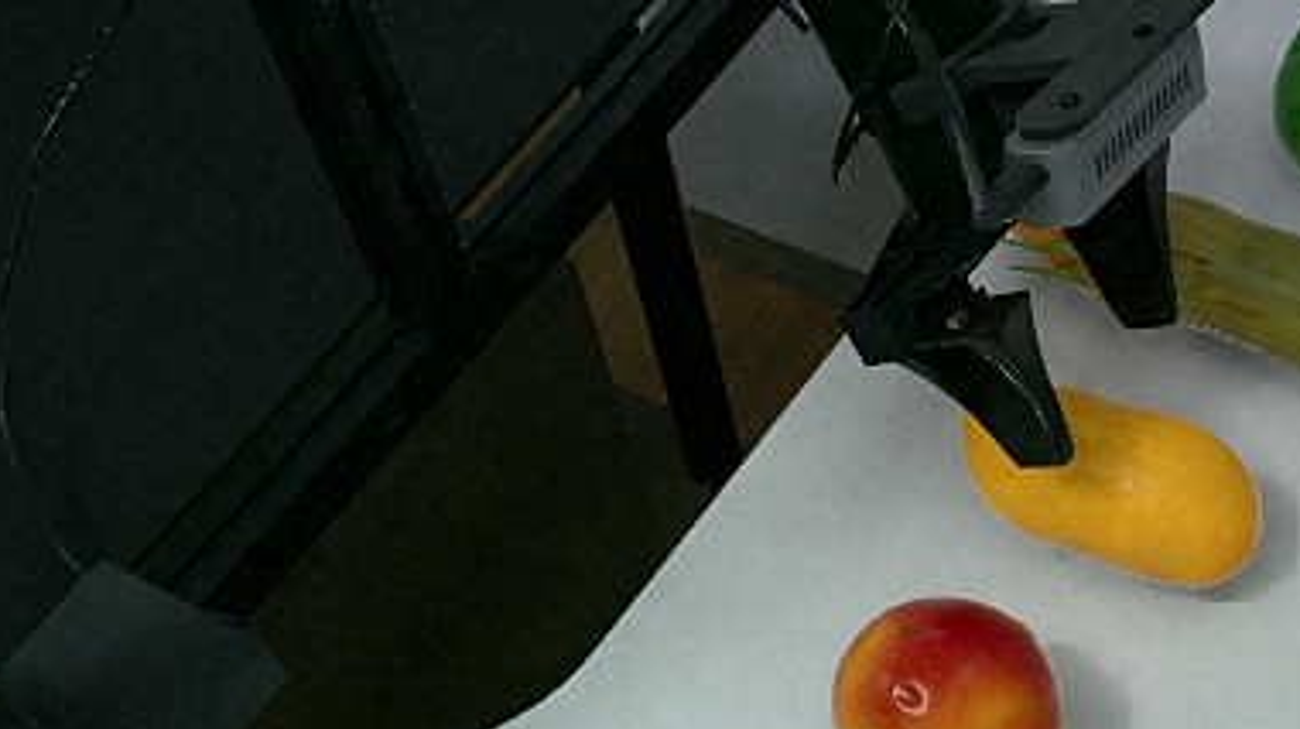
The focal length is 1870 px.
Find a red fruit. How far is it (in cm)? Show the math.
Position in the image: (928, 693)
Opposite edges: (831, 714), (1063, 706)
Size in the image = √((1063 − 831)² + (714 − 706)²) = 232 px
Real size ≈ 7.7 cm
Depth = focal length × real size ÷ size in the image = 1870 × 7.7 ÷ 232 = 62.1 cm
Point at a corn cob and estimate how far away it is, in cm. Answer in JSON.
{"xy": [1216, 275], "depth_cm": 72.9}
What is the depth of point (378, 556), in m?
1.104
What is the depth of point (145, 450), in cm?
79.0
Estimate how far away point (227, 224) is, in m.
0.860
